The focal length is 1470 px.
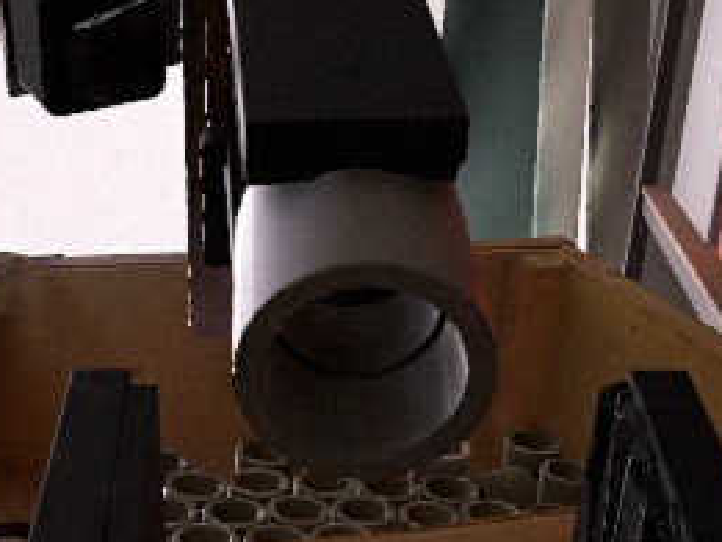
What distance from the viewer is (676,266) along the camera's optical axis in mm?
1593

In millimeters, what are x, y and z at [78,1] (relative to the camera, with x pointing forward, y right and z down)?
(258, -49, -47)

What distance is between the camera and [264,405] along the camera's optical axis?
0.590 ft

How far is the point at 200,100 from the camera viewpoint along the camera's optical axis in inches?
11.22

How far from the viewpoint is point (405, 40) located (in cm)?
20.8

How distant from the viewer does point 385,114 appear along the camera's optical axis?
18.9 cm

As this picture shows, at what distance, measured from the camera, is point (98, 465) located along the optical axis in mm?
144

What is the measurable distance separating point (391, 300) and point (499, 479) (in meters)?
0.595

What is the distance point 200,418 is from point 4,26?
521 mm

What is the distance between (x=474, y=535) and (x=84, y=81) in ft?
0.954

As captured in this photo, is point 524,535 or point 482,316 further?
point 524,535

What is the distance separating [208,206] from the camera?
0.920 ft

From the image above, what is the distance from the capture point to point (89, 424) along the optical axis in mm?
150

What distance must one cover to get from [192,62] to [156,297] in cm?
47.1

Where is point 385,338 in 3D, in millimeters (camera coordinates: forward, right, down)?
(207, 3, 10)

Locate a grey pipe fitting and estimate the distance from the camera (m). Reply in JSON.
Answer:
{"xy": [358, 380], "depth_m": 0.200}
